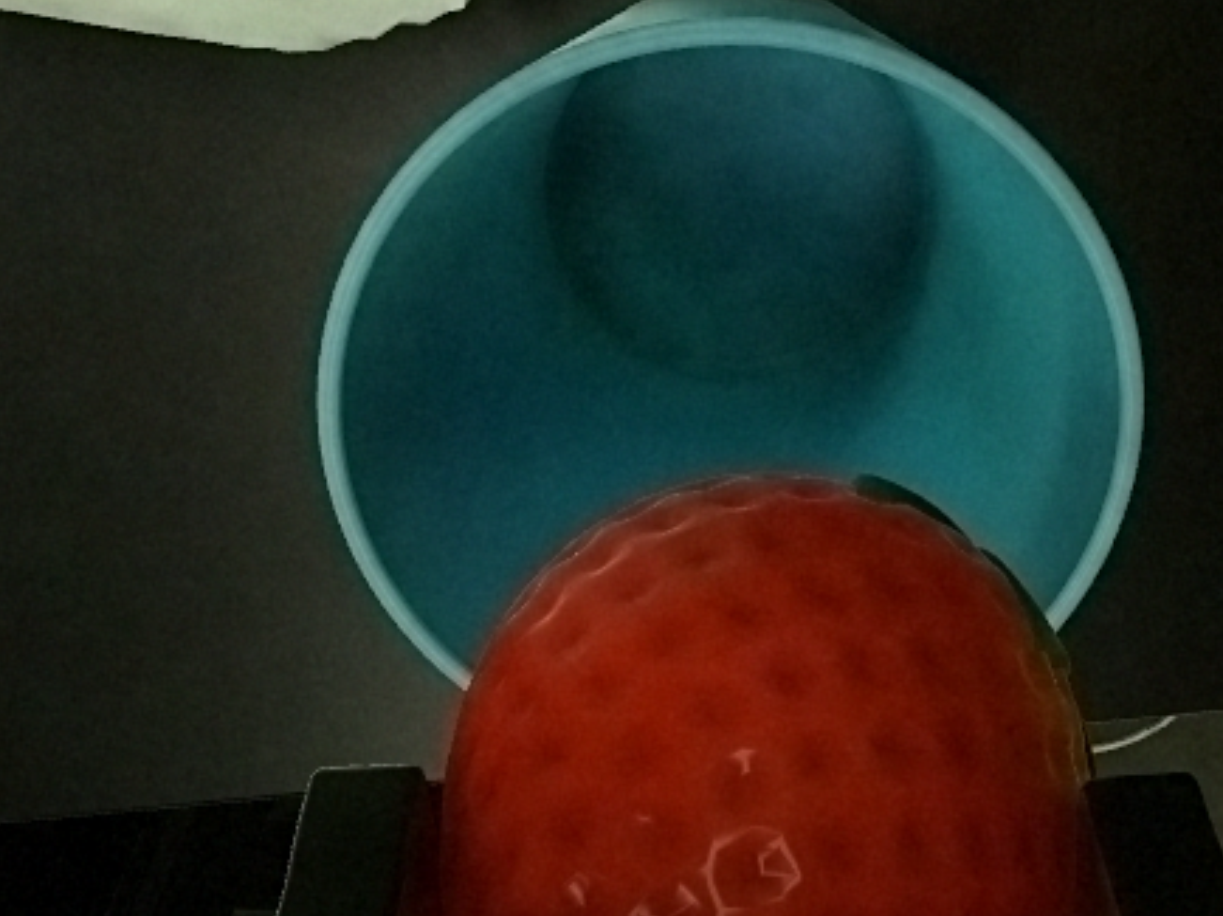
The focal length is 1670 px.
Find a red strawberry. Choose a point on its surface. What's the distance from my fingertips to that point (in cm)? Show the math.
Where the fingertips would meet: at (761, 879), depth ≈ 11.4 cm
Red strawberry: at (739, 877), depth ≈ 9.5 cm
Ahead = object depth − fingertip depth = 9.5 − 11.4 = -1.9 cm
Right of the fingertips ≈ -0.1 cm
Down from the fingertips ≈ -0.2 cm
Straight-line distance = √(ahead² + right² + down²) = √((-1.9)² + (-0.1)² + (-0.2)²) = 1.9 cm
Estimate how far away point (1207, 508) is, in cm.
26.3
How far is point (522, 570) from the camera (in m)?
0.191
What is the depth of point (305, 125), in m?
0.228
